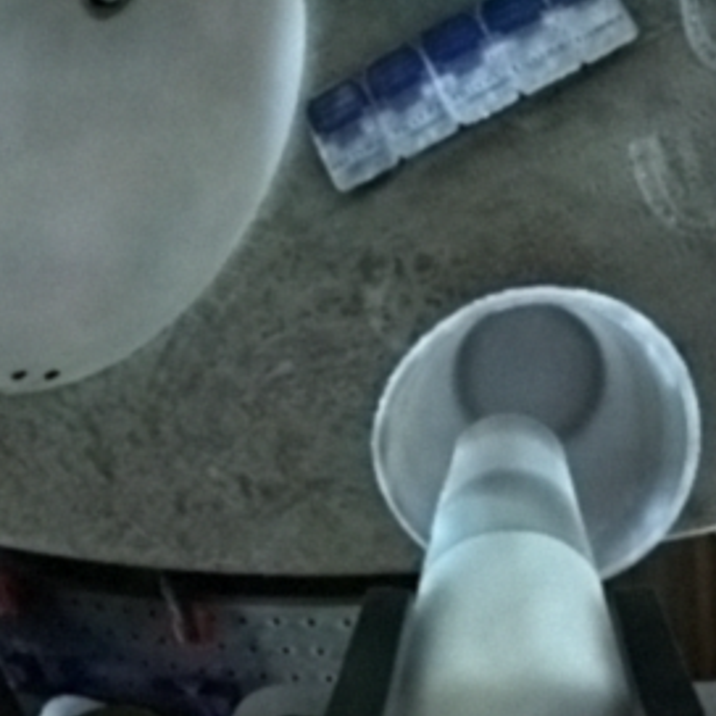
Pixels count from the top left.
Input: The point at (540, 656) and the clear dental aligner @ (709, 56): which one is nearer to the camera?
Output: The point at (540, 656)
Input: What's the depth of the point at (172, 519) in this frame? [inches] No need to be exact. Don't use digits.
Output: Fourteen inches
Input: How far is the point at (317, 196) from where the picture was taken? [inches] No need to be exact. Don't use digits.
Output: Eleven inches
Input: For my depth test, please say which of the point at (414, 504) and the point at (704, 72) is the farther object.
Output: The point at (704, 72)
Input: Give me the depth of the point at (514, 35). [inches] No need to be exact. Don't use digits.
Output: Ten inches
